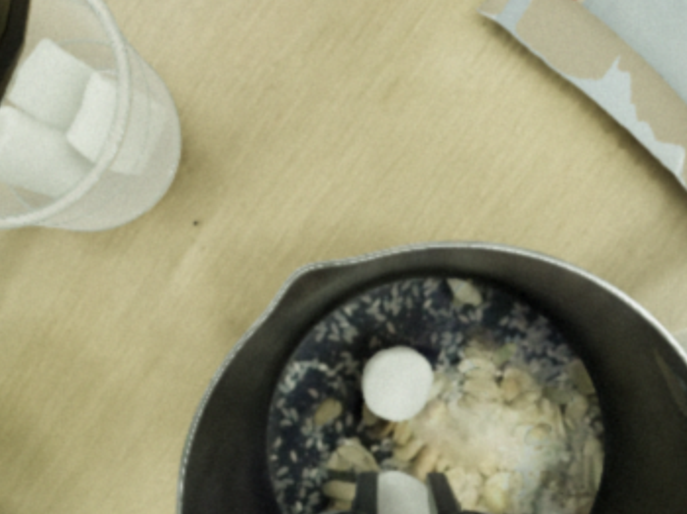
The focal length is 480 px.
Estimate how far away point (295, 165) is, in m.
0.213
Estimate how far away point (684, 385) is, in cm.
14.2
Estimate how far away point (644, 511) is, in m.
0.180
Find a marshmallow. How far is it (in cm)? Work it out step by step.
Location: (391, 399)
Opposite edges: (380, 415), (413, 349)
Apparent span = sqrt((413 - 380)**2 + (415 - 349)**2) = 74 px
True span ~ 2.8 cm
Distance from the camera = focal length * true span / apparent span = 480 * 2.8 / 74 = 18.2 cm
